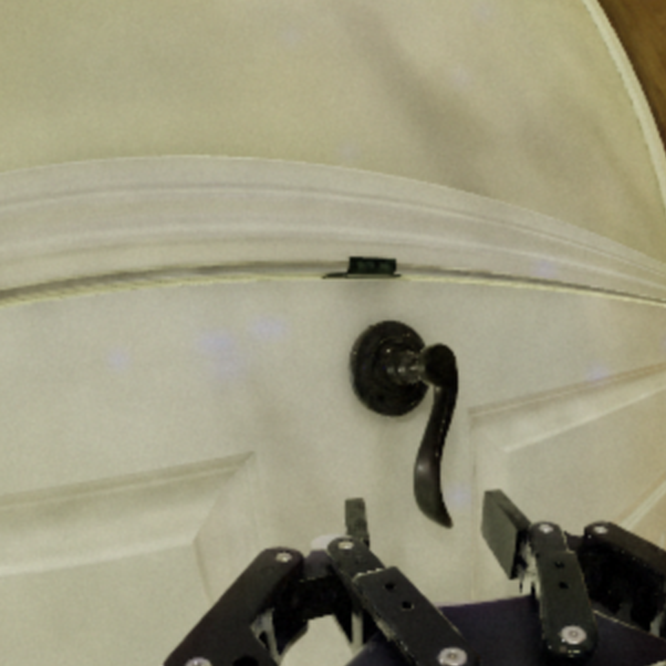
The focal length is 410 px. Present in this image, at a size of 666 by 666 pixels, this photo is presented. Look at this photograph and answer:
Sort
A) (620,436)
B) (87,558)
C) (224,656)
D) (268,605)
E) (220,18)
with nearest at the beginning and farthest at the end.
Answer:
(224,656)
(268,605)
(87,558)
(220,18)
(620,436)

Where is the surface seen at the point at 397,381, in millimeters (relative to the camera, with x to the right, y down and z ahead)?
(42, 31, 261)

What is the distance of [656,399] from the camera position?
52.5 centimetres

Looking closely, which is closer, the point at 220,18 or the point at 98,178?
the point at 98,178

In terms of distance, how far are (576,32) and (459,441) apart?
0.879 meters

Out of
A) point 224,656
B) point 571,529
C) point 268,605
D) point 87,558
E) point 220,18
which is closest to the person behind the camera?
point 224,656

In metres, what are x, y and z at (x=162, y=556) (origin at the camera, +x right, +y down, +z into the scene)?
(-0.099, 0.123, 0.193)

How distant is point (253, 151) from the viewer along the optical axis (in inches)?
9.76

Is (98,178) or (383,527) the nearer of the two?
(98,178)

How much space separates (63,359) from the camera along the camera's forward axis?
0.185 meters

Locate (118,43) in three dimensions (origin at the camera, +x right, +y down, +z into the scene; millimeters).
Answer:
(-146, -210, 211)

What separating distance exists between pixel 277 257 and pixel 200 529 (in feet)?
0.550

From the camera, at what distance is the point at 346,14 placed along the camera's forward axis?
302mm

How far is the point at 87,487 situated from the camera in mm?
183

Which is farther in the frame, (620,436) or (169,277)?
(620,436)

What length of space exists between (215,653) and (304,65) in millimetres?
347

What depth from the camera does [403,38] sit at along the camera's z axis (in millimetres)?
330

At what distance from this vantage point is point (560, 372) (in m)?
0.376

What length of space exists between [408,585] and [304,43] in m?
0.358

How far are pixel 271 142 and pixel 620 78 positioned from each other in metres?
0.956

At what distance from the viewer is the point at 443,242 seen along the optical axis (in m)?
0.300

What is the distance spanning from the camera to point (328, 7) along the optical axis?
29.4 cm

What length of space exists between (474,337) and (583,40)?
796 mm
